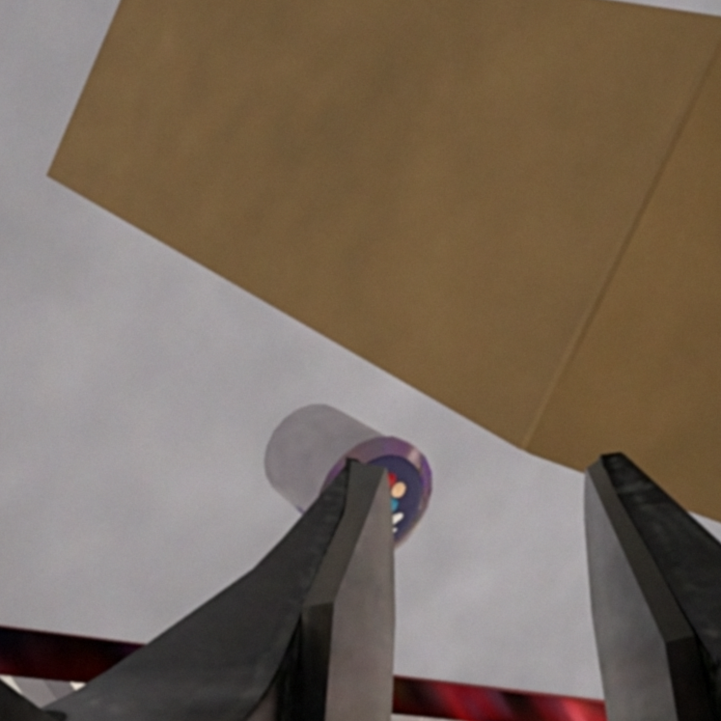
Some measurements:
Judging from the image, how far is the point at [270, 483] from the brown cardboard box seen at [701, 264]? 27.8 cm
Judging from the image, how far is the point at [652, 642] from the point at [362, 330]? 16.1 cm
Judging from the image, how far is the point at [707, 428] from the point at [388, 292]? 6.8 cm
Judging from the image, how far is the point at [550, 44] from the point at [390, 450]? 22.4 cm
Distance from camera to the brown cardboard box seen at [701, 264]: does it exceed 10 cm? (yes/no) yes
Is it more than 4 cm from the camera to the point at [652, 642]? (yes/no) yes
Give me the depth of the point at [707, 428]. 23.4 cm
